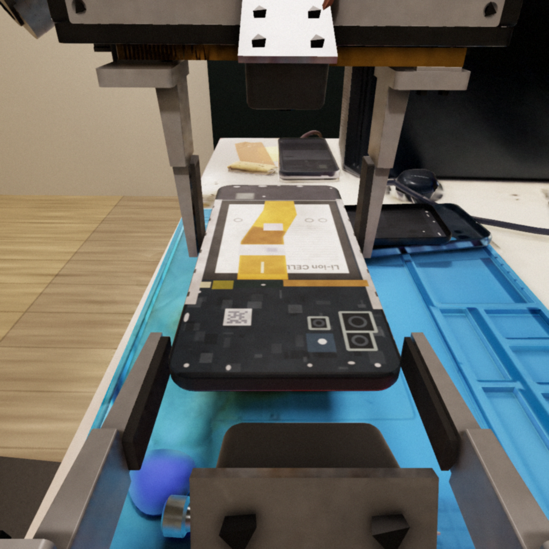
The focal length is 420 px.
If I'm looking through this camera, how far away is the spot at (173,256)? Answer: 15.6in
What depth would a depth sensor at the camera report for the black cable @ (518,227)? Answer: 17.0in
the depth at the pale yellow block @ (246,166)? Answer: 23.4in
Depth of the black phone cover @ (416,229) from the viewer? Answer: 15.9in
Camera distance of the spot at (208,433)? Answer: 9.2in
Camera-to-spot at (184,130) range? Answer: 6.8in
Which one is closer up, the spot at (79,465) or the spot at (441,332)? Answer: The spot at (79,465)
